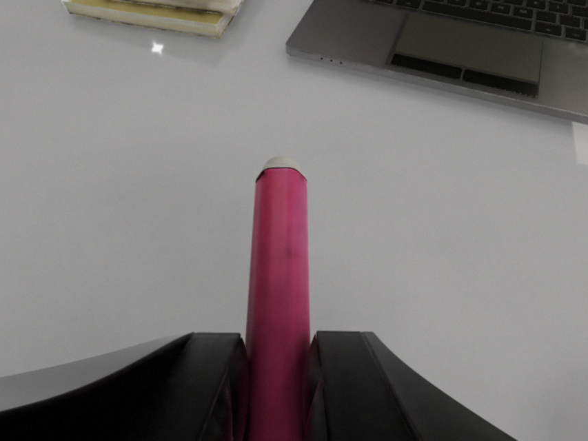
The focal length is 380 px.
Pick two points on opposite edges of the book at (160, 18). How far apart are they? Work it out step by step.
Actual size: about 15.3 cm
Edges: (64, 6), (227, 27)
Size in the image = sqrt((227 - 64)^2 + (27 - 6)^2) = 164 px
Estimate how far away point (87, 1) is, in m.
0.334
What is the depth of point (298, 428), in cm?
7.1
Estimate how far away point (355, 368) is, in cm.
6.2
